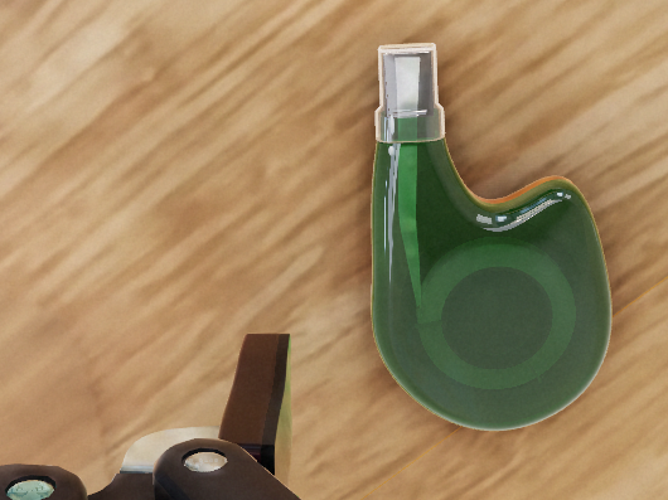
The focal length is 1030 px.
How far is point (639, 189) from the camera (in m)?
0.22
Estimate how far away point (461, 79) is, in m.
0.21
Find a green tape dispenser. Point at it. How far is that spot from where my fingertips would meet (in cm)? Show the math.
Where the fingertips would meet: pixel (513, 372), depth: about 17.1 cm
Green tape dispenser: pixel (504, 297), depth: about 21.1 cm
Ahead = object depth - fingertip depth = 21.1 - 17.1 = 4.0 cm
Right of the fingertips: about 0.5 cm
Down from the fingertips: about -1.1 cm
Total distance = sqrt(ahead^2 + right^2 + down^2) = sqrt(4.0^2 + 0.5^2 + (-1.1)^2) = 4.2 cm
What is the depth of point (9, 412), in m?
0.24
